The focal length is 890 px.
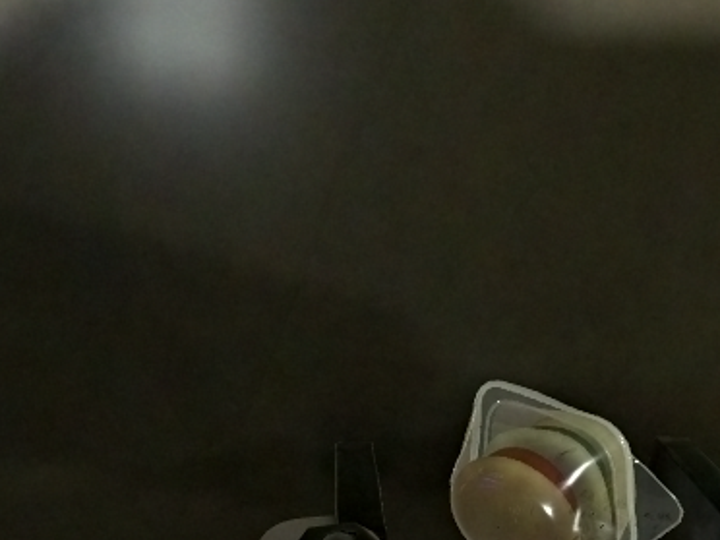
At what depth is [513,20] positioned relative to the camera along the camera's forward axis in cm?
16.2

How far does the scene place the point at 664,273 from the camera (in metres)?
0.171

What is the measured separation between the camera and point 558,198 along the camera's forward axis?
16.8 centimetres

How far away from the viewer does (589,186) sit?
16.8 cm

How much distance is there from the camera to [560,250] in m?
0.170

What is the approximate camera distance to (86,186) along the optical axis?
16.6 centimetres

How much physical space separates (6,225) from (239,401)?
2.11 inches

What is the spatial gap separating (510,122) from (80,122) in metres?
0.078

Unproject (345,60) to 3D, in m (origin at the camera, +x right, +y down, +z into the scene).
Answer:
(-0.002, -0.037, 0.162)

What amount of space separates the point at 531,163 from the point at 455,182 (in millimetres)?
15

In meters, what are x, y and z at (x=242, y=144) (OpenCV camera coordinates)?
(-0.021, -0.023, 0.165)

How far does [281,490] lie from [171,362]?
0.112ft

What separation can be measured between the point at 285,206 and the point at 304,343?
27mm

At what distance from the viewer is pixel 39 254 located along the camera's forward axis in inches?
6.60

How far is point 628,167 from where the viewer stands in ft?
0.548

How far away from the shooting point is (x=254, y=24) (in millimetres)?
161

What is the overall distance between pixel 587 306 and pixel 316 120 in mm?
63

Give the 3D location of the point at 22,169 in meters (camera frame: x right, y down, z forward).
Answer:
(-0.061, -0.018, 0.165)
